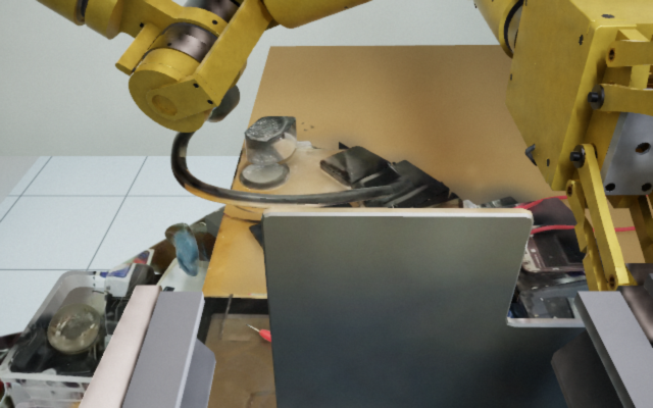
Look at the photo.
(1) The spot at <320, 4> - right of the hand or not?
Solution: No
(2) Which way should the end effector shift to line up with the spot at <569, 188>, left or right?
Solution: Right
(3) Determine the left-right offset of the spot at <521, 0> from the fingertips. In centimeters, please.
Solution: 10.4 centimeters to the right
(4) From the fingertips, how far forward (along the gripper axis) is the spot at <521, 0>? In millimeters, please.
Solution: 259 millimeters
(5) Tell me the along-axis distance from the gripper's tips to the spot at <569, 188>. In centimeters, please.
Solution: 13.6 centimeters
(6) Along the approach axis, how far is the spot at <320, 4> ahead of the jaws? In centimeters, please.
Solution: 41.4 centimeters
